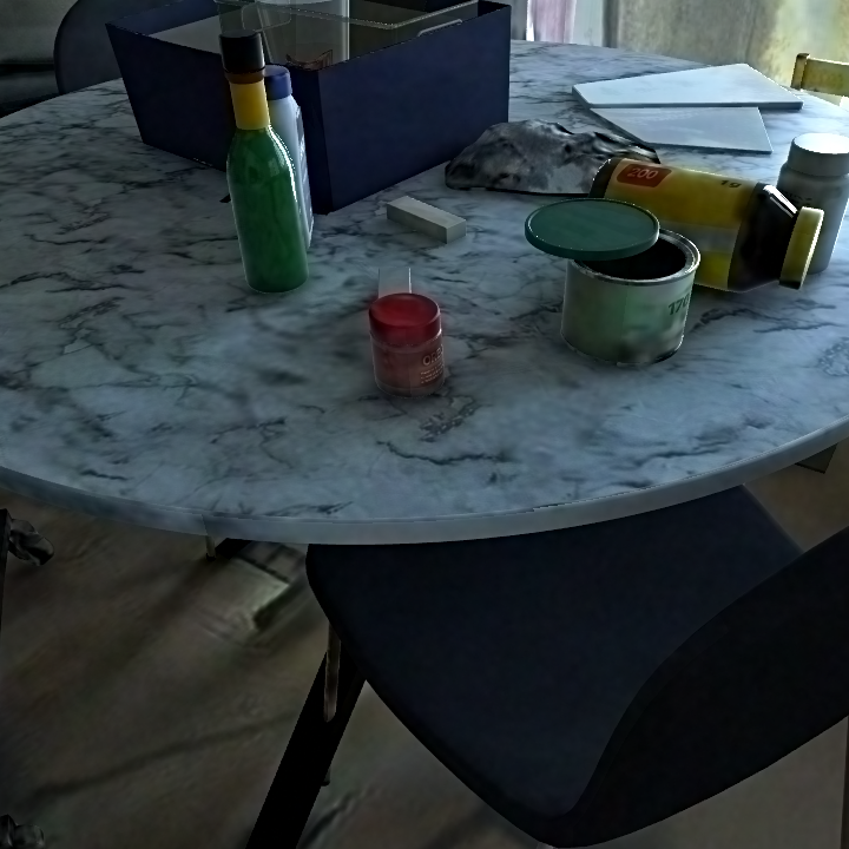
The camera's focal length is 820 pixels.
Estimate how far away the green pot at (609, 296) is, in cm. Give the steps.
True size ≈ 7.9 cm
Edges: (565, 287), (688, 303)
Apparent size = √((688 − 565)² + (303 − 287)²) = 124 px
Distance from the camera = focal length × true size ÷ apparent size = 820 × 7.9 ÷ 124 = 52.2 cm
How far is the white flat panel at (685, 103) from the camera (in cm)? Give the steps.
True size ≈ 21.0 cm
Edges: (574, 96), (759, 109)
Apparent size = √((759 − 574)² + (109 − 96)²) = 185 px
Distance from the camera = focal length × true size ÷ apparent size = 820 × 21.0 ÷ 185 = 93.1 cm
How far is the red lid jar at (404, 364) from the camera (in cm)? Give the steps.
True size ≈ 4.4 cm
Edges: (374, 365), (444, 363)
Apparent size = √((444 − 374)² + (365 − 363)²) = 70 px
Distance from the camera = focal length × true size ÷ apparent size = 820 × 4.4 ÷ 70 = 51.5 cm
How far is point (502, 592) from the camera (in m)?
0.784
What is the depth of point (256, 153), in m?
0.564
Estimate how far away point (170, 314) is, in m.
0.609
